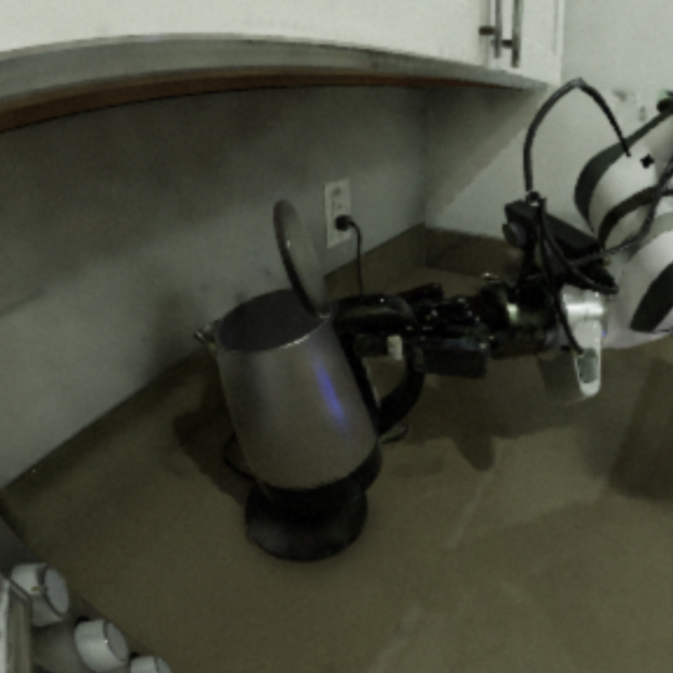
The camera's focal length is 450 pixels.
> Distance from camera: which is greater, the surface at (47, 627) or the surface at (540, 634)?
the surface at (540, 634)
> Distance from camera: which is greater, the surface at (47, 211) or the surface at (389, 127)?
the surface at (389, 127)
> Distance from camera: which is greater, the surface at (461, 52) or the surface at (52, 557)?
the surface at (52, 557)
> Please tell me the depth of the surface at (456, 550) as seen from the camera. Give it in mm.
421 millimeters
